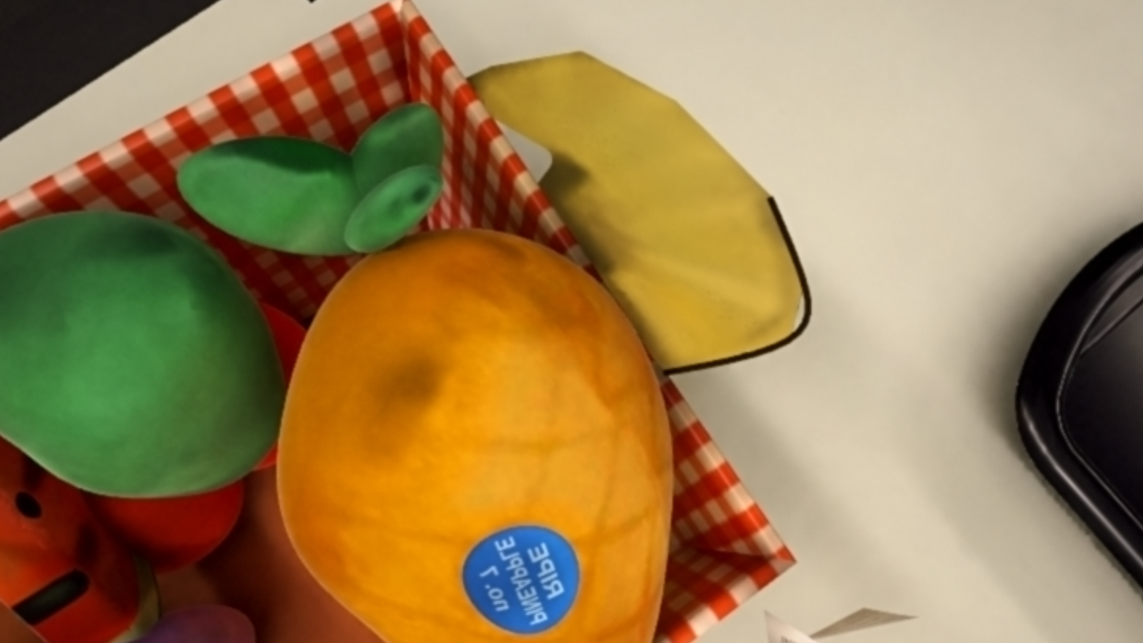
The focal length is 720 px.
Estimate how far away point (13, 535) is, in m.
0.17
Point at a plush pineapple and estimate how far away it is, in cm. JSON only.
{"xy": [508, 373], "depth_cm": 12.9}
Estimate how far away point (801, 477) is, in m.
0.27
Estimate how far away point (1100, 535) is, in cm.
24.3
